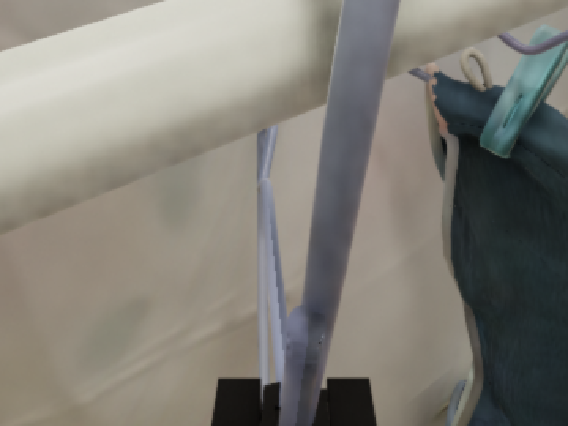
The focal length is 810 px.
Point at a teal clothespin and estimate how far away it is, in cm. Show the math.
Position in the image: (540, 81)
Opposite edges: (508, 83), (539, 102)
Span in the image = sqrt((539 - 508)**2 + (102 - 83)**2) = 36 px
True span ~ 1.5 cm
Distance from the camera = focal length * true span / span in the image = 810 * 1.5 / 36 = 33.8 cm
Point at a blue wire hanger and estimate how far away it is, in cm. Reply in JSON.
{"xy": [349, 92], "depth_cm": 5.2}
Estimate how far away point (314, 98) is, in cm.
6.9
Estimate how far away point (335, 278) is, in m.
0.068
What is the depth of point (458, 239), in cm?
39.1
